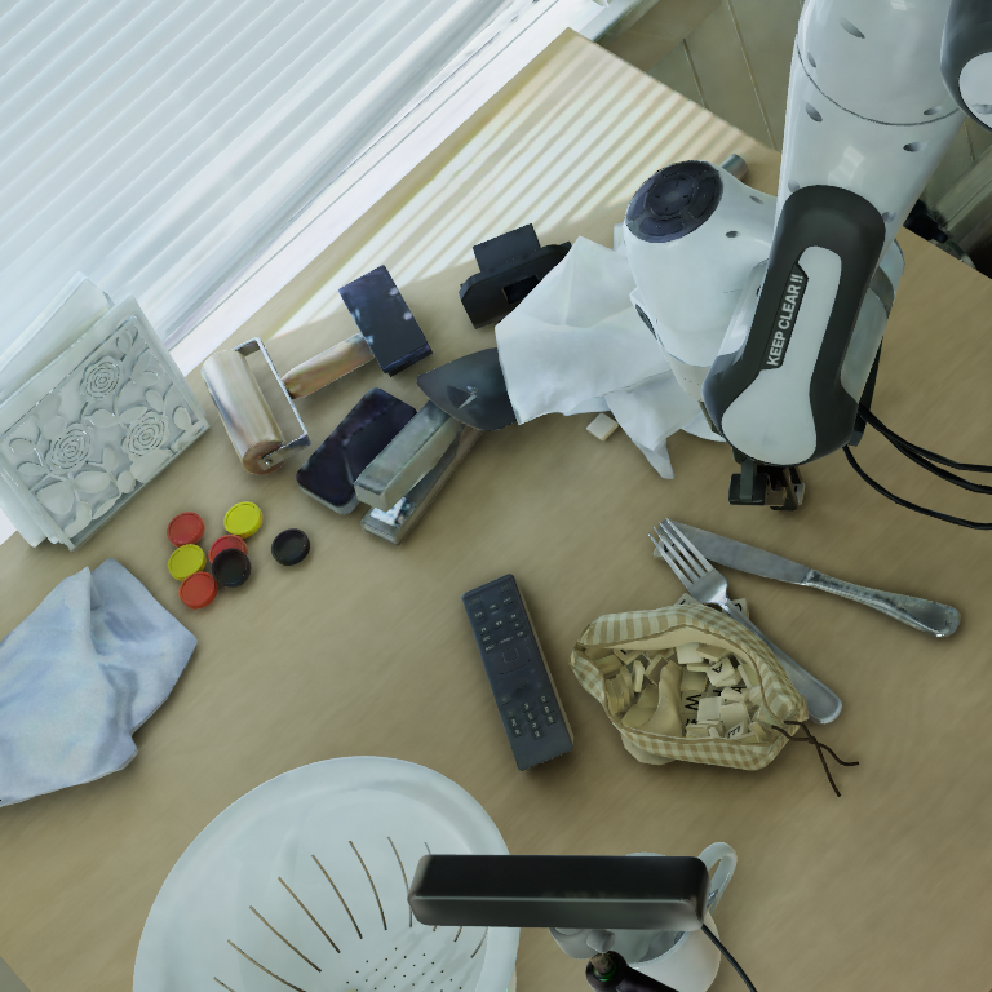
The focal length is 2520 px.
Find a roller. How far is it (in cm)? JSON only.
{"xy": [261, 452], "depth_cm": 206.7}
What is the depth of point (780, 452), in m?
1.606
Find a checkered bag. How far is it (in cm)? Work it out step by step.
Location: (599, 634)
Opposite edges: (704, 763), (729, 617)
Apparent span = √((729 - 704)² + (763 - 617)²) = 148 px
Physical span ≈ 11.2 cm
Distance = focal length × physical span / apparent span = 2520 × 11.2 / 148 = 190.7 cm
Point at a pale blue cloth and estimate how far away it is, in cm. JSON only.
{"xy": [82, 702], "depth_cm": 195.9}
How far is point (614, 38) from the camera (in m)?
2.314
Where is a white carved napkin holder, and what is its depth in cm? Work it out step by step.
Location: (43, 411)
Opposite edges: (30, 500), (171, 370)
Apparent span = √((171 - 30)² + (500 - 370)²) = 192 px
Physical span ≈ 15.7 cm
Distance = focal length × physical span / apparent span = 2520 × 15.7 / 192 = 206.1 cm
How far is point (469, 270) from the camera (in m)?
2.147
